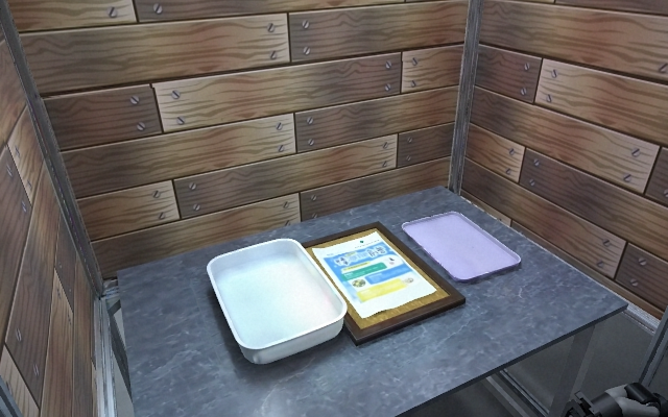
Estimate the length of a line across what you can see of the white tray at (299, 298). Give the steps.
True size ≈ 25.1 cm
Opposite edges: (225, 317), (326, 276)
Size in pixels = sqrt((326 - 225)^2 + (317 - 276)^2) = 109 px
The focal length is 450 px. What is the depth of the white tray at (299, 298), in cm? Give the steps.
Distance from the camera = focal length * true size / size in pixels = 450 * 25.1 / 109 = 103.6 cm
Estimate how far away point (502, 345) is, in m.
0.979
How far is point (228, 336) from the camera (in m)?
1.019
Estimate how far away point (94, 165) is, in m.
1.092
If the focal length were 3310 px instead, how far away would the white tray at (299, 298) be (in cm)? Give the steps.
Distance from the camera = focal length * true size / size in pixels = 3310 * 25.1 / 109 = 762.2 cm
